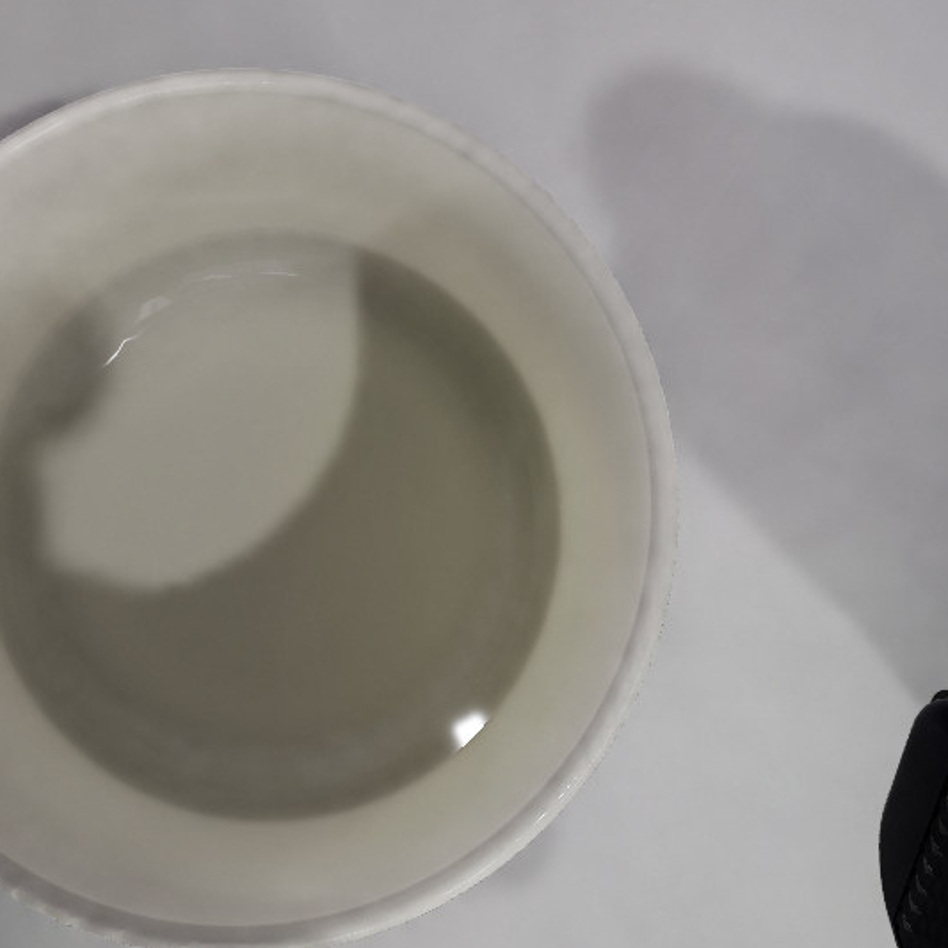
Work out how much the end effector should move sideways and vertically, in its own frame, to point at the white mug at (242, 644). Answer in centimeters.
left by 1 and down by 5
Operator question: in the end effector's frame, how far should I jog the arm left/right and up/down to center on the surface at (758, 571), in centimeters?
right by 7 and down by 5
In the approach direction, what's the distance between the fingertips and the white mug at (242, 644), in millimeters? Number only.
61
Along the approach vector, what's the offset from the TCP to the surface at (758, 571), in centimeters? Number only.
8
